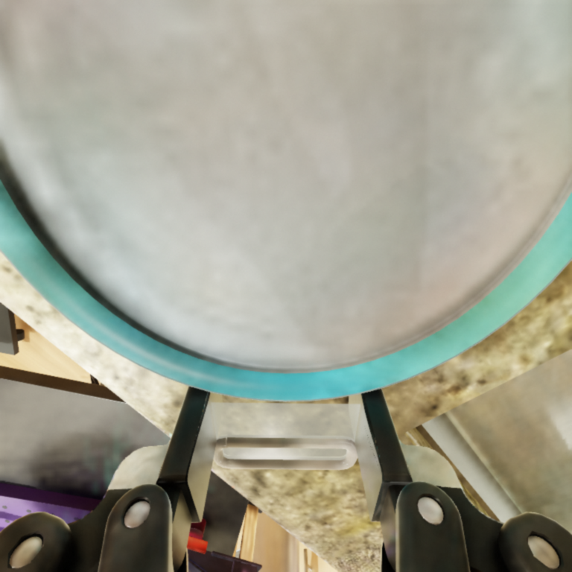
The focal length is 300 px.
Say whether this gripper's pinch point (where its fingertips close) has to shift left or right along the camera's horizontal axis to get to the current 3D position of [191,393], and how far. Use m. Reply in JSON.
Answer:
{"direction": "left", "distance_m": 0.028}

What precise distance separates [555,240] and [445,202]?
2.7 cm

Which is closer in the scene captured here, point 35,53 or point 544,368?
point 35,53

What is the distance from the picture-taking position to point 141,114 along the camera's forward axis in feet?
0.204

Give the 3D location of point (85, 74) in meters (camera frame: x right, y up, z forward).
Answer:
(-0.040, 0.042, 0.060)

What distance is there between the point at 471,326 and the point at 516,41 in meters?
0.061

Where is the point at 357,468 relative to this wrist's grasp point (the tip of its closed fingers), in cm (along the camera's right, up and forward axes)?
(3.4, -5.2, 3.3)

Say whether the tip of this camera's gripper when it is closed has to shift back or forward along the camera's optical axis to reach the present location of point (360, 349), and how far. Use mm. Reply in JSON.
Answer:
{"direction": "back", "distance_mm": 23}

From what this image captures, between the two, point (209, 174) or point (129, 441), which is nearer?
point (209, 174)

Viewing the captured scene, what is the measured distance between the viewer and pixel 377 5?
0.180 feet

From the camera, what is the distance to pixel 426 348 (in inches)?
3.16

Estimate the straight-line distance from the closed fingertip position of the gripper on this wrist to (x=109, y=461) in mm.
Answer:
314

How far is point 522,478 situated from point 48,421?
534mm

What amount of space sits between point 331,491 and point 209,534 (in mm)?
309

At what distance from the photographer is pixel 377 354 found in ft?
0.280

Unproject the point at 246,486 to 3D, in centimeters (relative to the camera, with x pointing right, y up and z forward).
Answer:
(-1.9, -9.9, 14.7)

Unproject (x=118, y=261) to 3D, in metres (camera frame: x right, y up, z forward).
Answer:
(-0.042, 0.006, 0.075)

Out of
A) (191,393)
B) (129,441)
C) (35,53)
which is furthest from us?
(129,441)

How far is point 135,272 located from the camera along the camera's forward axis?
0.076 m

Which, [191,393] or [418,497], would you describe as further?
[191,393]

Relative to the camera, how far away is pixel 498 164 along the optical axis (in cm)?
6.6

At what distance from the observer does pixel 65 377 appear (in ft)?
3.941

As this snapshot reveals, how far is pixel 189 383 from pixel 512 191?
95mm

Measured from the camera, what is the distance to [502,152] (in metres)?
0.065

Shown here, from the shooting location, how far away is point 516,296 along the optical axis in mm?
74

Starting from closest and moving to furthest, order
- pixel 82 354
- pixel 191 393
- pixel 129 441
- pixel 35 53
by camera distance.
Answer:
pixel 35 53
pixel 191 393
pixel 82 354
pixel 129 441
